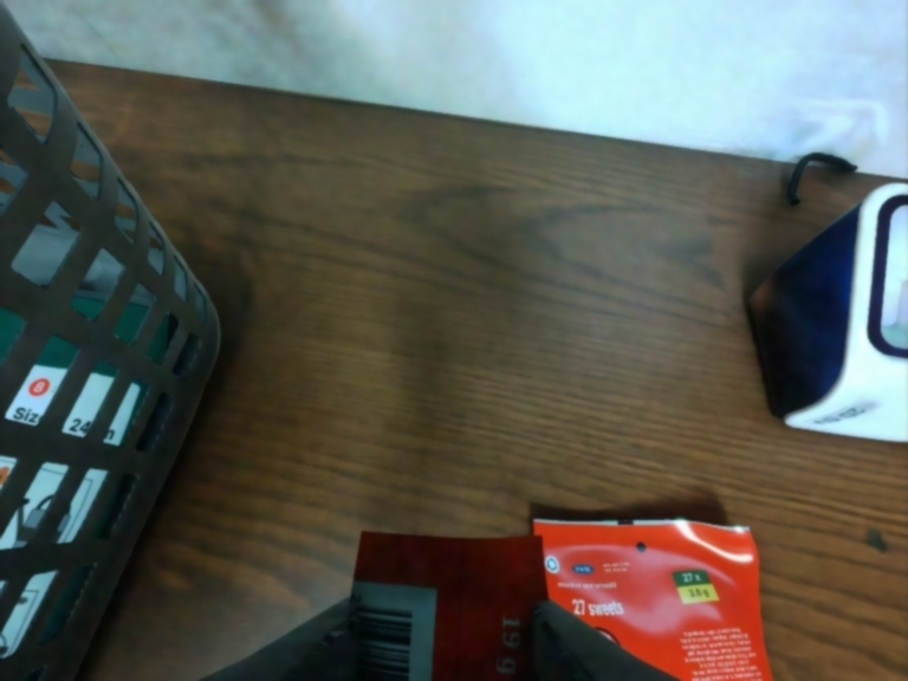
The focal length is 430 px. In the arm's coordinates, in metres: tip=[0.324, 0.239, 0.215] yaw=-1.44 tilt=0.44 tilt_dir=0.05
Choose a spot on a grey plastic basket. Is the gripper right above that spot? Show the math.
Grey plastic basket: pixel (49, 170)
Where the gripper would land: (440, 561)
Offset right in the picture ≈ -0.112 m
Offset up in the picture ≈ 0.110 m
Picture right, in the arm's axes = (cos(yaw), sin(yaw)) = (cos(-1.44), sin(-1.44)) = (0.130, -0.991)
Picture up, in the arm's axes = (-sin(yaw), cos(yaw)) = (0.991, 0.130)
Move = offset right × picture right + offset up × picture up = -0.112 × (0.130, -0.991) + 0.110 × (0.991, 0.130) = (0.094, 0.125) m
Goal = tip + move = (0.324, 0.239) + (0.094, 0.125) = (0.418, 0.364) m
Length of the move = √(0.094² + 0.125²) = 0.156 m
Lined up (within 0.02 m)? 0.156 ≥ 0.02, so no
